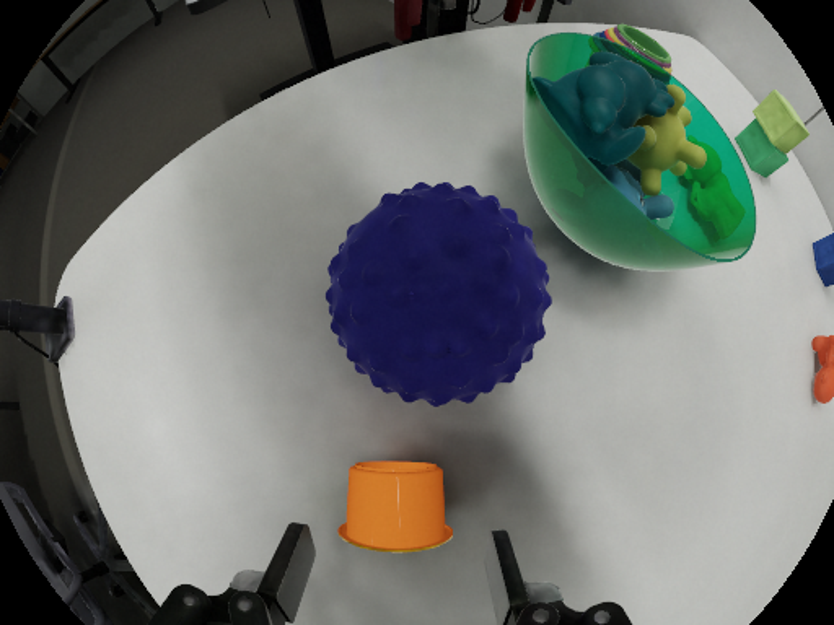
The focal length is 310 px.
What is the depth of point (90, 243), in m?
0.177
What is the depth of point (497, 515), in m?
0.142
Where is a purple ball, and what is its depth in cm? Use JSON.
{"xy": [468, 300], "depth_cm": 8.2}
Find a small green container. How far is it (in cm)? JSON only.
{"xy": [657, 52], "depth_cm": 15.1}
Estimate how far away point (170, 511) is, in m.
0.135
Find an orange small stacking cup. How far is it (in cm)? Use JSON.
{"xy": [386, 506], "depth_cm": 10.4}
